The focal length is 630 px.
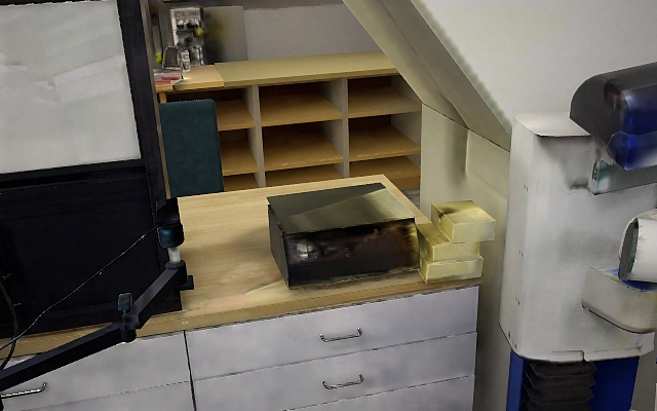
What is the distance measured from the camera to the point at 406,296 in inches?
64.75

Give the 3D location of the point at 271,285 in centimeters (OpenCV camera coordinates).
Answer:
(-14.9, 20.8, 164.4)

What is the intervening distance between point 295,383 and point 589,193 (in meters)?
0.873

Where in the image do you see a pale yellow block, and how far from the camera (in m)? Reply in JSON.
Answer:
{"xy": [433, 250], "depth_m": 1.602}

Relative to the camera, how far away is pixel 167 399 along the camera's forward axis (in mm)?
1576

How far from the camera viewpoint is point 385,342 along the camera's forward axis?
167.4 cm

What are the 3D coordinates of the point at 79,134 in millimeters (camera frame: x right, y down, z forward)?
(-523, -150, 1321)

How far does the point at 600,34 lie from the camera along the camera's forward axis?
5.012 feet

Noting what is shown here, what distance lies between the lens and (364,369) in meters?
1.682

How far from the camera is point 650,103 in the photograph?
1032 mm

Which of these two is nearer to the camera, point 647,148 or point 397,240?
point 647,148

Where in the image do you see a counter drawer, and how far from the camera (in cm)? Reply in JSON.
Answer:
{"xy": [455, 305], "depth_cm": 168.5}

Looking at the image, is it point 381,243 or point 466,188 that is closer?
point 381,243

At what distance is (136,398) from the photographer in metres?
1.553

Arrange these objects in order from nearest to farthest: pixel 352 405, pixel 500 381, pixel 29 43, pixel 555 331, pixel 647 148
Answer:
pixel 647 148 → pixel 29 43 → pixel 555 331 → pixel 352 405 → pixel 500 381

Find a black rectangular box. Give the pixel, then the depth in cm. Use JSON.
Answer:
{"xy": [329, 210], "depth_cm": 165.0}

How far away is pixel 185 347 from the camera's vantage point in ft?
5.026

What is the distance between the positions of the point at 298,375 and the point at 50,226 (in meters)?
0.710

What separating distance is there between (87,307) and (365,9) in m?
1.128

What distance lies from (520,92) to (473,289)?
525 millimetres
